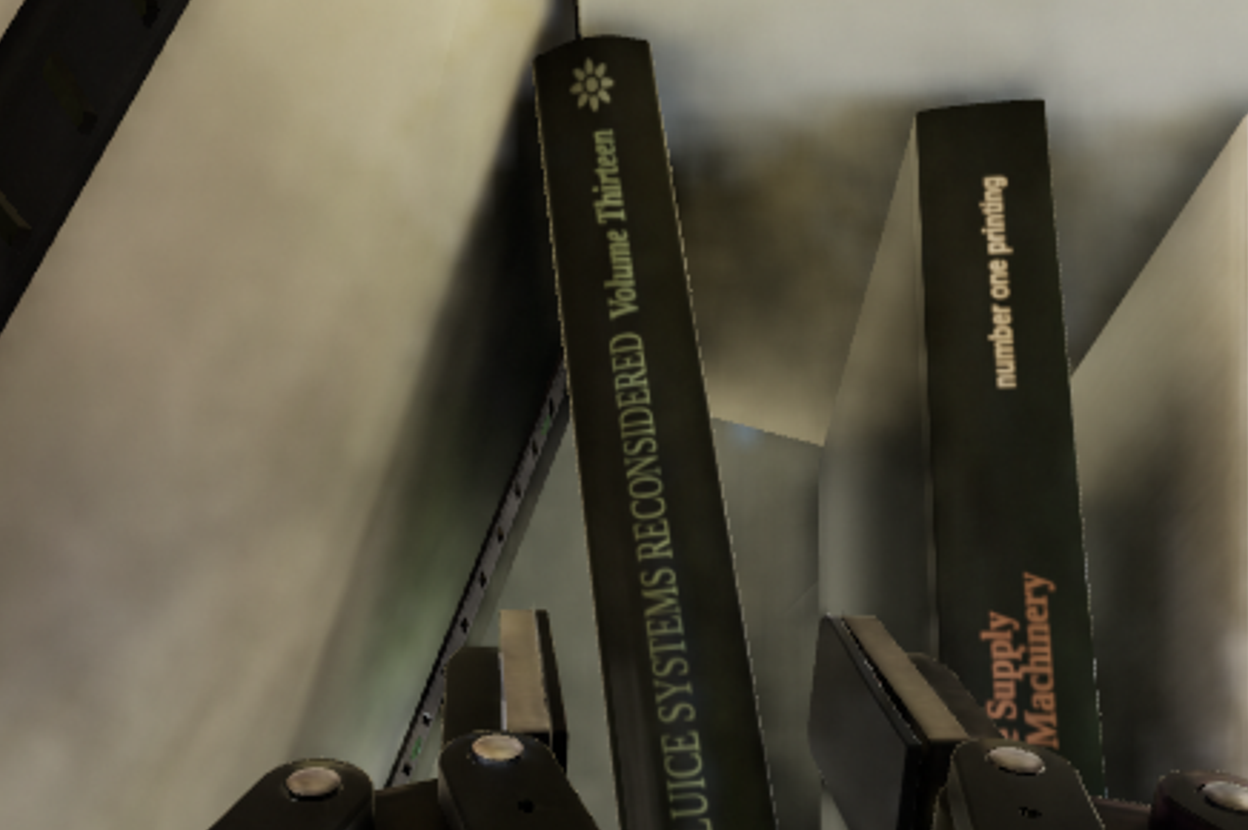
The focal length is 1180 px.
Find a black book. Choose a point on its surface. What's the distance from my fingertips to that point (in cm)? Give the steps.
Where the fingertips would meet: pixel (677, 670), depth ≈ 16.7 cm
Black book: pixel (622, 267), depth ≈ 21.4 cm
Ahead = object depth - fingertip depth = 21.4 - 16.7 = 4.7 cm
Right of the fingertips ≈ -0.2 cm
Down from the fingertips ≈ -6.8 cm
Distance = √(ahead² + right² + down²) = √(4.7² + (-0.2)² + (-6.8)²) = 8.3 cm
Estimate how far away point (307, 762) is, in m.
0.118
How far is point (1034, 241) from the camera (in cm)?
20.3
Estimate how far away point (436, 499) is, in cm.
27.4
